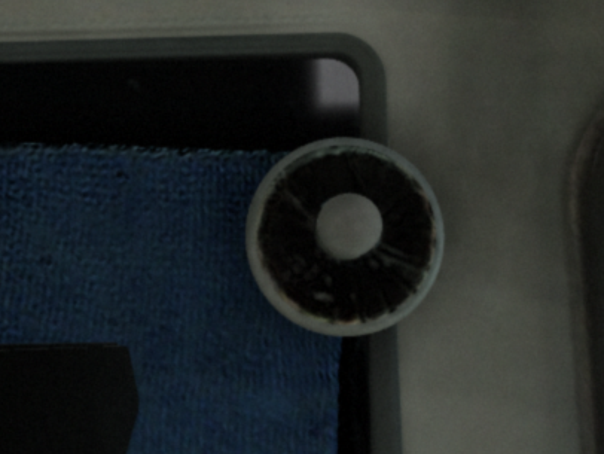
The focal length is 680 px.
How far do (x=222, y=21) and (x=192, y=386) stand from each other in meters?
0.10

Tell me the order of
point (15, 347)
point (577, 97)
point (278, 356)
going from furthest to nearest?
point (577, 97) → point (278, 356) → point (15, 347)

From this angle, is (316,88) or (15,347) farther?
(316,88)

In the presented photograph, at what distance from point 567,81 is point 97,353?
16.0 centimetres

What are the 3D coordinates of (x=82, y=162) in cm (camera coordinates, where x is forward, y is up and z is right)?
(17.5, 1.6, -5.6)

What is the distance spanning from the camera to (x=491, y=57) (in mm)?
192

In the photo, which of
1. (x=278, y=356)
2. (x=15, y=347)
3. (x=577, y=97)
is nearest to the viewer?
(x=15, y=347)

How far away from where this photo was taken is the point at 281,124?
185 millimetres

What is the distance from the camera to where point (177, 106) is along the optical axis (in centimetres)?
18.6

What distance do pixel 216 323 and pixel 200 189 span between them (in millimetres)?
34

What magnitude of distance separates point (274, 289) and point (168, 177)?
1.76 inches

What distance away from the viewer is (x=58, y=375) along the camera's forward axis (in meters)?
0.07

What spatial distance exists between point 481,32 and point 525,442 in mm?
114

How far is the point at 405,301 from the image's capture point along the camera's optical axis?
0.498 feet

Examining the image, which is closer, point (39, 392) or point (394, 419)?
point (39, 392)

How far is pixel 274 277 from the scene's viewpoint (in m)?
0.15

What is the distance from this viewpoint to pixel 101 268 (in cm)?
17.3

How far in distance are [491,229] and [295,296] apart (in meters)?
0.07

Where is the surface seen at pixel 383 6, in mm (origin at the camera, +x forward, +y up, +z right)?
(195, 63, 23)

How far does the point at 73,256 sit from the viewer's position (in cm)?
17.3

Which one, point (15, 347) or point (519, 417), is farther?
point (519, 417)

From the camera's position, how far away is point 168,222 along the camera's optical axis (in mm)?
174

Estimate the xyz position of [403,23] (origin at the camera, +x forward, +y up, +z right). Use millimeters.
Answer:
(194, 58, 29)
